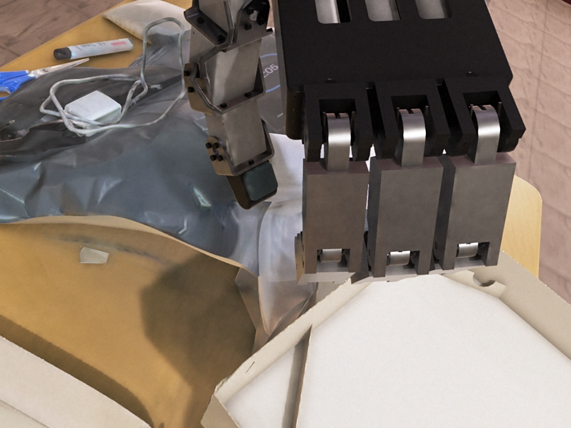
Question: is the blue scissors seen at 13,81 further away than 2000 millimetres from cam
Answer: No.

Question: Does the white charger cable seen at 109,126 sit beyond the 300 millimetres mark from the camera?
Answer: Yes.

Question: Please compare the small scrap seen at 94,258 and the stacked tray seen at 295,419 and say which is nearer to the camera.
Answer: Going with the stacked tray.

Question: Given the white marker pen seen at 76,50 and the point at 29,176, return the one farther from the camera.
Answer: The white marker pen seen at 76,50 is further away.

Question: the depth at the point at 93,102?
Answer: It's about 690 millimetres away.

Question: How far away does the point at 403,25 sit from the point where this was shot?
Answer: I'd estimate 295 millimetres.

